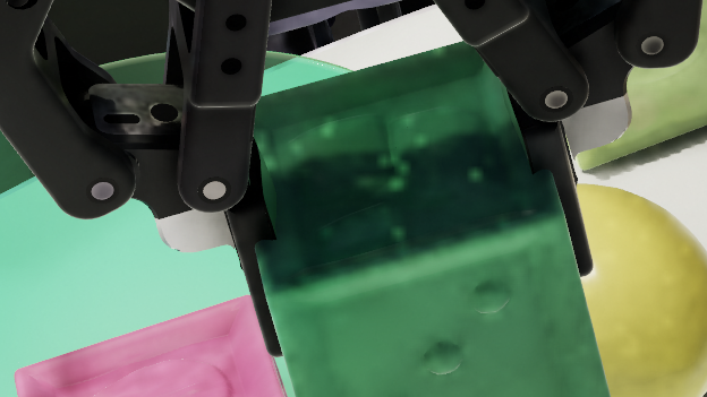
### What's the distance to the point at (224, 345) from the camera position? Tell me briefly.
It's roughly 110.1cm from the lens.

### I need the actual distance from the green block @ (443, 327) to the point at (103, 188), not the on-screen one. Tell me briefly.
About 6.6cm, straight-line.

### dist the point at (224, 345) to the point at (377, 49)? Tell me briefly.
About 16.8cm, straight-line.

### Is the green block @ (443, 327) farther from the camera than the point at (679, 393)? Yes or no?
no

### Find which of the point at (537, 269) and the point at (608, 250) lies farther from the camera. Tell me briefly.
The point at (608, 250) is further away.

